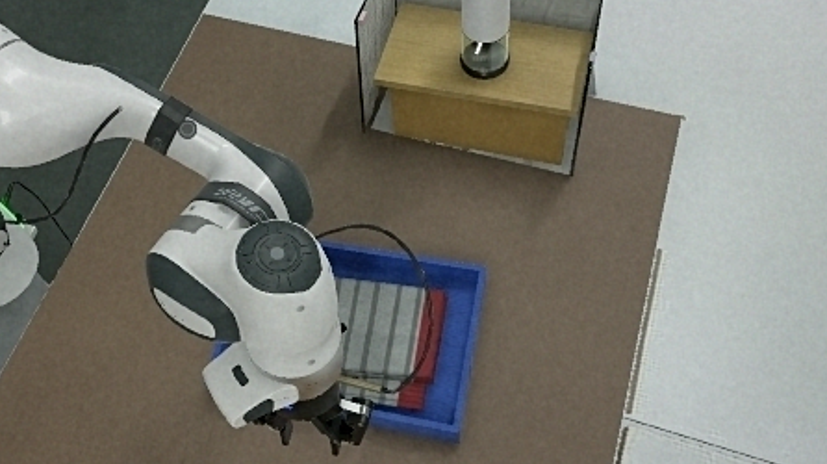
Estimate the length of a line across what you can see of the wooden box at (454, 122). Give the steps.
Actual size ≈ 24.3 cm
Endpoints: (391, 112), (565, 141)
Apparent size = √((565 − 391)² + (141 − 112)²) = 176 px
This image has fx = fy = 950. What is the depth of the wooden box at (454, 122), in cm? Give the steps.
Distance = focal length × actual size ÷ apparent size = 950 × 24.3 ÷ 176 = 131.2 cm
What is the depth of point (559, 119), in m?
1.250
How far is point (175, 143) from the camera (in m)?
0.899
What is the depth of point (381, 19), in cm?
135.0
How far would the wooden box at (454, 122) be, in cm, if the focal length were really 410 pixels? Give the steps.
Distance = focal length × actual size ÷ apparent size = 410 × 24.3 ÷ 176 = 56.6 cm
